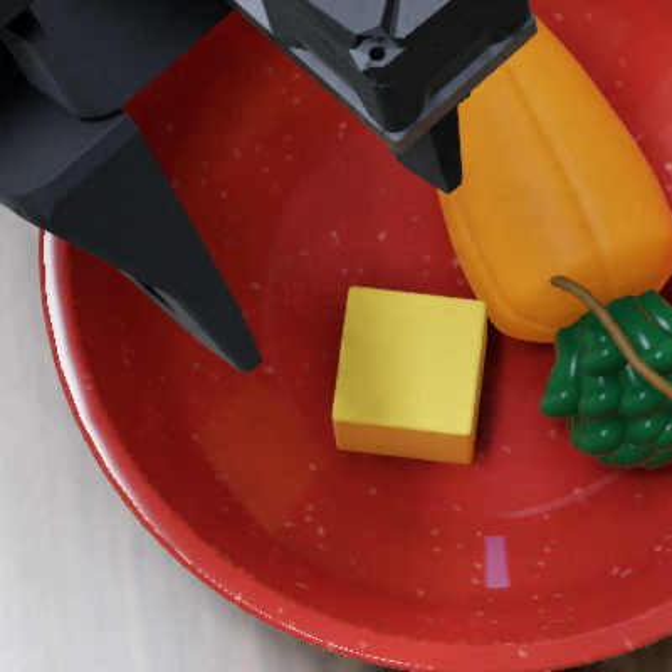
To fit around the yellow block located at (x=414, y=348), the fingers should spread 2.8 cm.
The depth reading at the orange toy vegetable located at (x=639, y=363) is 76.7 cm.
